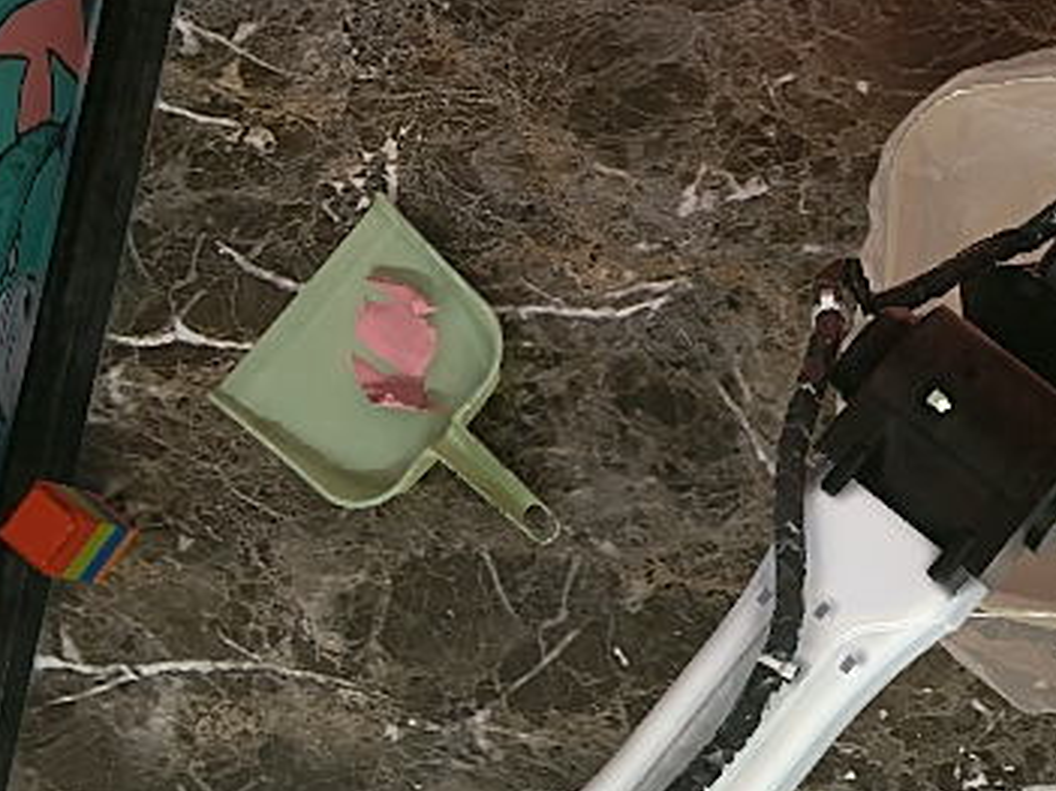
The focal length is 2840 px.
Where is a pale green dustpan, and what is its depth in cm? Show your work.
Pixel: (314, 407)
Opposite edges: (346, 507), (499, 327)
Span in pixels = sqrt((499 - 346)**2 + (507 - 327)**2) = 236 px
Physical span ~ 11.1 cm
Depth = focal length * physical span / span in pixels = 2840 * 11.1 / 236 = 133.6 cm
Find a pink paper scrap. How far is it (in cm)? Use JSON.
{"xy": [404, 329], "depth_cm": 136.5}
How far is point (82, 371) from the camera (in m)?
1.456
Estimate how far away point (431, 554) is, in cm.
134.1
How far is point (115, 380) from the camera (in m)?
1.402
